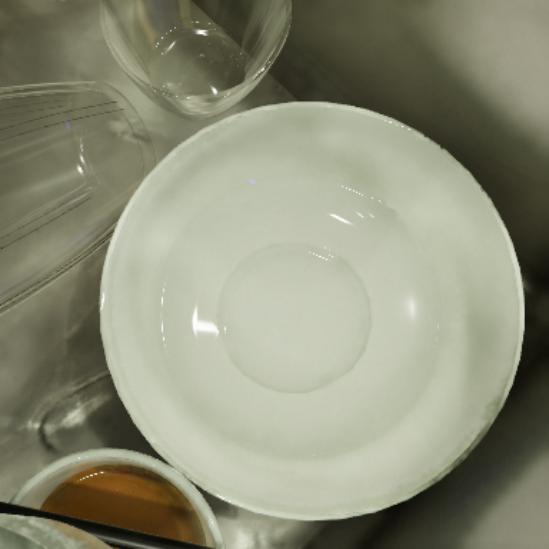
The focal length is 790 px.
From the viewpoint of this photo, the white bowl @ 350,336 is 34.7cm away.
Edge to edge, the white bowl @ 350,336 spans 16.8cm.
